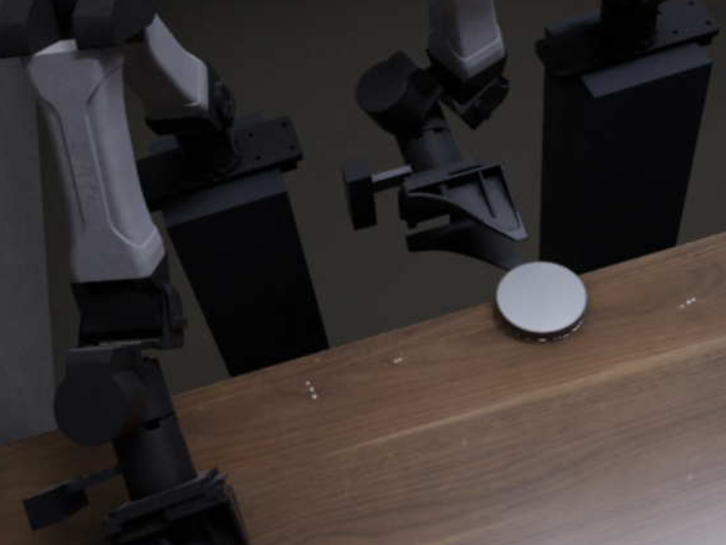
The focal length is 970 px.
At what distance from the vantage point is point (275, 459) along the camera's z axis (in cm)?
87.3

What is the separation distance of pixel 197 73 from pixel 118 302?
29.0 centimetres

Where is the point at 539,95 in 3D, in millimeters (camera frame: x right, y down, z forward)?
(421, -424, 2362)

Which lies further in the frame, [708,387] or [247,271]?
[247,271]

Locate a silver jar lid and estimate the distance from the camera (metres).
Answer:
(531, 310), 0.920 metres

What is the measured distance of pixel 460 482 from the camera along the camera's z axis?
838mm

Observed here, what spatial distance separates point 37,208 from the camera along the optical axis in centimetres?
229.4

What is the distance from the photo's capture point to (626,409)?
862 millimetres

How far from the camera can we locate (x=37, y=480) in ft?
2.92

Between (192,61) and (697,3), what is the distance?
0.61 m

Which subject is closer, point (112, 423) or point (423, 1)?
point (112, 423)

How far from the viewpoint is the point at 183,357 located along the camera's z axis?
201.9cm

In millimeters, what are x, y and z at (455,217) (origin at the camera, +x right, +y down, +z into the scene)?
(96, -57, 1021)

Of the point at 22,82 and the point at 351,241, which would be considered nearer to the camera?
the point at 351,241

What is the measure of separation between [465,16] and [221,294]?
1.484 feet

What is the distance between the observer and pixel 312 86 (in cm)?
248.7

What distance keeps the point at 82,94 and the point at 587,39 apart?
0.66m

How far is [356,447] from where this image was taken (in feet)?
2.86
